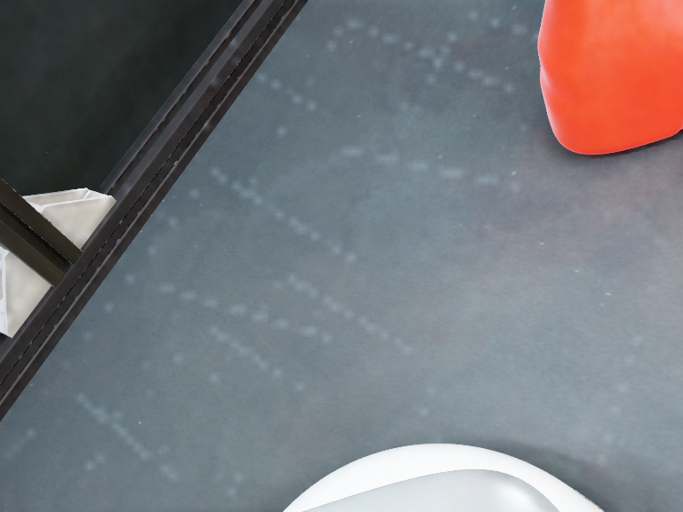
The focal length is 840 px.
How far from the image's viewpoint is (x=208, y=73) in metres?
0.417

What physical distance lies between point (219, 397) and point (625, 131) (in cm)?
18.2

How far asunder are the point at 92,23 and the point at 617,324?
26.3 centimetres

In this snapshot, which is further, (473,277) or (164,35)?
(164,35)

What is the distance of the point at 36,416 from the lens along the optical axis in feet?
1.168

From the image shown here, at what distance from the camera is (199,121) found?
419mm

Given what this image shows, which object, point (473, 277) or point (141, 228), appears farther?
point (141, 228)

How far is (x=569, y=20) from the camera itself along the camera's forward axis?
275 mm

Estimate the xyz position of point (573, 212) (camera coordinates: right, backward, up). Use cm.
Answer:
(8.6, -31.0, 1.6)

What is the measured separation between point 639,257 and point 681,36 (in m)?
0.075

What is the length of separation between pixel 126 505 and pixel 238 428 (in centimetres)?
5.0

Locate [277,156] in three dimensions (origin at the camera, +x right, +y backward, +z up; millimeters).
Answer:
(-30, -391, 46)

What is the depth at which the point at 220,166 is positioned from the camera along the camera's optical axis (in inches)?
15.85

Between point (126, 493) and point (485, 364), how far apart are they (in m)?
0.142

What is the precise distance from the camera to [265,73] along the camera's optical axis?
43.1cm

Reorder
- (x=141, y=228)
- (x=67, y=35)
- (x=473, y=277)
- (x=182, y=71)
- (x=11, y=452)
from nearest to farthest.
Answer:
(x=473, y=277)
(x=11, y=452)
(x=67, y=35)
(x=141, y=228)
(x=182, y=71)

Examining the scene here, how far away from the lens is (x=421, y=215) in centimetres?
33.8

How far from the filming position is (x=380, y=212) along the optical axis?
347 mm

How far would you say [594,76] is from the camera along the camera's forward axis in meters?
0.284

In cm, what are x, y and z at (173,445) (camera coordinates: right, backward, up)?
(-6.4, -32.0, -7.2)

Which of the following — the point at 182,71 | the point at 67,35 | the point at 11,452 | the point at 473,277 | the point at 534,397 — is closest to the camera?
the point at 534,397

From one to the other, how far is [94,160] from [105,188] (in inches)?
0.74

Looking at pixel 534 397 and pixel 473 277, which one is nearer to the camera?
pixel 534 397
